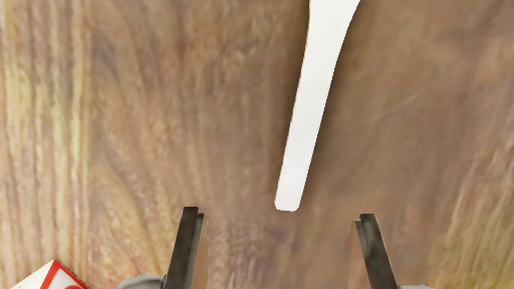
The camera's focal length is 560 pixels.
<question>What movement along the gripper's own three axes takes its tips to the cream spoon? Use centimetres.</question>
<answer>1.5 cm right, 0.5 cm up, 7.2 cm forward</answer>
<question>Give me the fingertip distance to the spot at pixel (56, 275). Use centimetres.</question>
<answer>approximately 13.2 cm</answer>
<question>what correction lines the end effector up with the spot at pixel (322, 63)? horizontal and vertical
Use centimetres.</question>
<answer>1.9 cm right, 2.6 cm up</answer>
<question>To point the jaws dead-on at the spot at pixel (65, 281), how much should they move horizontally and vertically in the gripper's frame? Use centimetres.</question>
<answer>8.6 cm left, 7.1 cm down</answer>
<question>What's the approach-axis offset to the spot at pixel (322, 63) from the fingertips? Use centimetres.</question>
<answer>approximately 7.0 cm</answer>
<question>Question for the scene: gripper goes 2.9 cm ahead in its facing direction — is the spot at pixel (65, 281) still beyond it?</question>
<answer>yes</answer>
